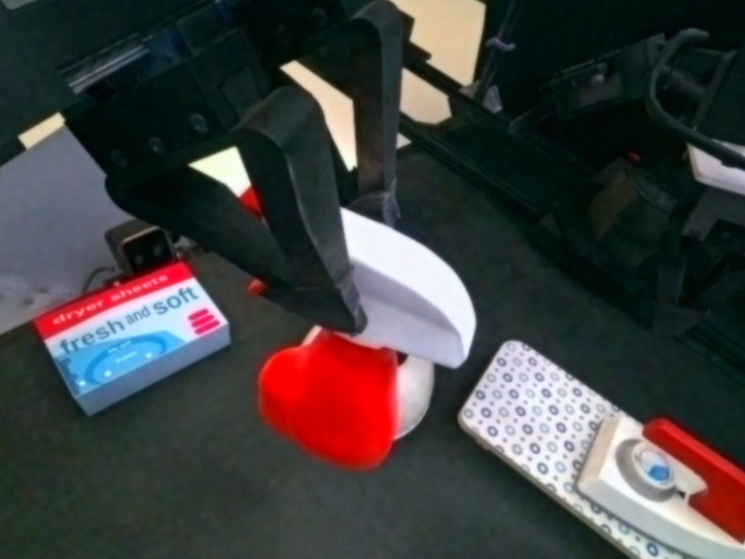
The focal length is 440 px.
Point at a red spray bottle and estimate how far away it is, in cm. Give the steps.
Location: (357, 427)
Edge pixels: (259, 375), (398, 417)
Span in the image = √((398 - 259)² + (417 - 375)²) = 145 px
Physical span ≈ 7.2 cm
Depth = focal length × physical span / span in the image = 440 × 7.2 / 145 = 21.8 cm
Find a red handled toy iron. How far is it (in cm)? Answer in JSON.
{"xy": [646, 489], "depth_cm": 32.1}
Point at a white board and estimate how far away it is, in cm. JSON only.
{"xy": [520, 429], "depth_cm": 35.8}
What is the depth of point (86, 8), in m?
0.061
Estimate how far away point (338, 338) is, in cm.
16.3
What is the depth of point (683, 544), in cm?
31.6
